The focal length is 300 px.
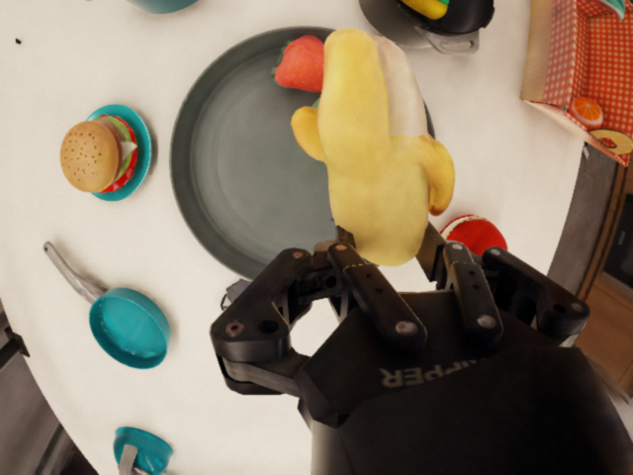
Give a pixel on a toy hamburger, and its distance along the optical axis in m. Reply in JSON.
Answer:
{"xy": [97, 162], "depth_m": 0.199}

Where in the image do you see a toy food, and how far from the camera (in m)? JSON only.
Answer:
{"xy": [119, 127], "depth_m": 0.222}

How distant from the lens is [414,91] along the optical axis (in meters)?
0.117

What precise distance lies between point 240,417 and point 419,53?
557 mm

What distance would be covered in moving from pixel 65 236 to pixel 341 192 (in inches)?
13.72

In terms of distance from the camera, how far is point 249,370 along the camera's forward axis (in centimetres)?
8.1

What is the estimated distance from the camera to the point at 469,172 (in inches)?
12.39

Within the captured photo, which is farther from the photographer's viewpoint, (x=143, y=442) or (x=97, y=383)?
(x=143, y=442)

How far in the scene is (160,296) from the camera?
0.319m

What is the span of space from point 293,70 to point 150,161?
0.535 ft

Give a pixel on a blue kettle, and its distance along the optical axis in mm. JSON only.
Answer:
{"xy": [136, 444], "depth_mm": 377}

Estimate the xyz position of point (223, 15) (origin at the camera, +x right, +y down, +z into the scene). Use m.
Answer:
(-0.091, -0.216, 0.224)

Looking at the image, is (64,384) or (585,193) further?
(585,193)

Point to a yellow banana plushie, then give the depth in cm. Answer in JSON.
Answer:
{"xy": [374, 199], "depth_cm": 12.8}

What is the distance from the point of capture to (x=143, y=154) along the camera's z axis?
0.254 metres

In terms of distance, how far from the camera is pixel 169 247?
0.300 metres

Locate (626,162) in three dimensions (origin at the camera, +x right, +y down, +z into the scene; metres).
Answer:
(0.411, -0.099, 0.232)

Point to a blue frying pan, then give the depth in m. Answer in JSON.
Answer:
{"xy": [138, 338], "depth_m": 0.332}

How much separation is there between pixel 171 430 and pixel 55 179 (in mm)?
450

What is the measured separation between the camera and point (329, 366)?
0.072m

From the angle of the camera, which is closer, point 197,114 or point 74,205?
point 197,114

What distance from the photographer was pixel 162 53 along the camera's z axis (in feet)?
0.750
